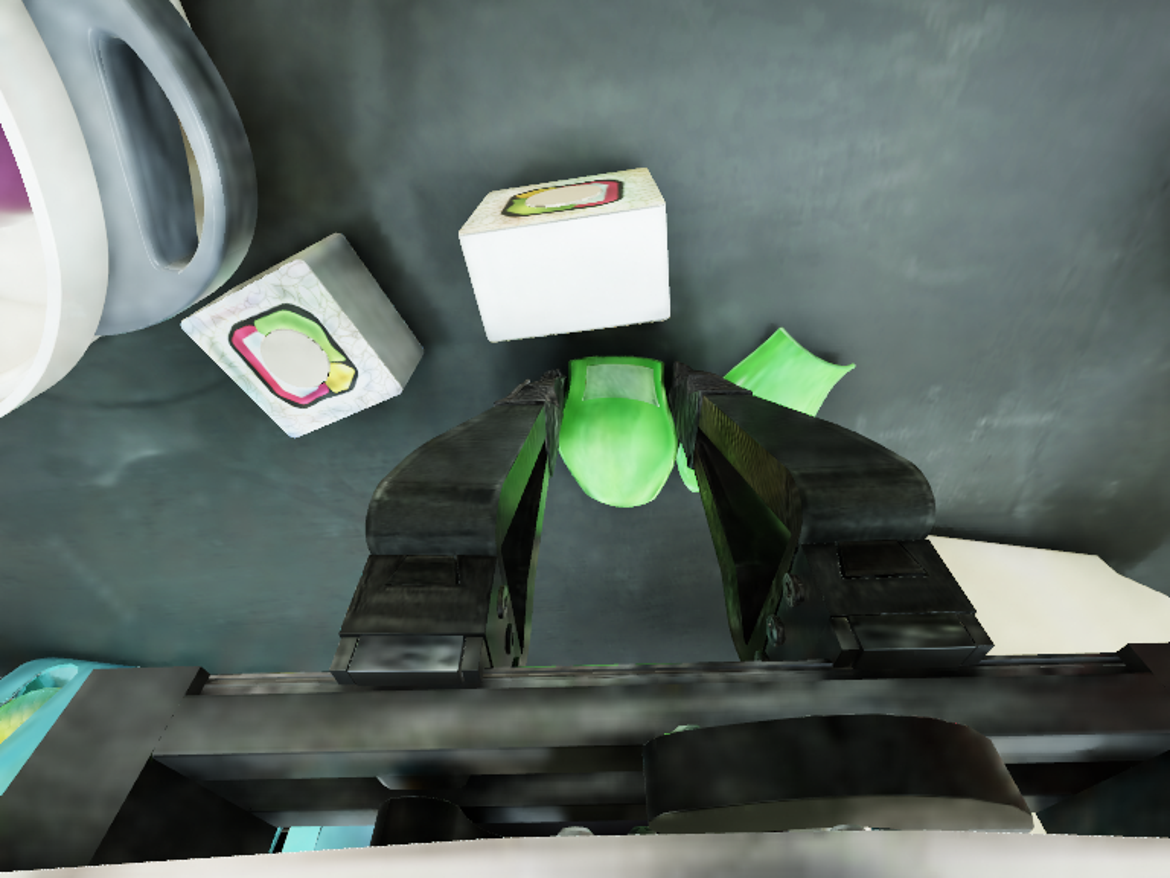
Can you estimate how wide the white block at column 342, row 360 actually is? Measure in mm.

approx. 42 millimetres

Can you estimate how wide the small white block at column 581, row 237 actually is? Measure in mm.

approx. 36 millimetres

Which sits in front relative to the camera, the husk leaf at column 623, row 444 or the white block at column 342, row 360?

the white block

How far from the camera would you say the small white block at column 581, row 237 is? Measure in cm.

approx. 8.9 centimetres

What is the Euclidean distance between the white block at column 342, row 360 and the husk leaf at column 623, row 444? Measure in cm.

approx. 8.4 centimetres

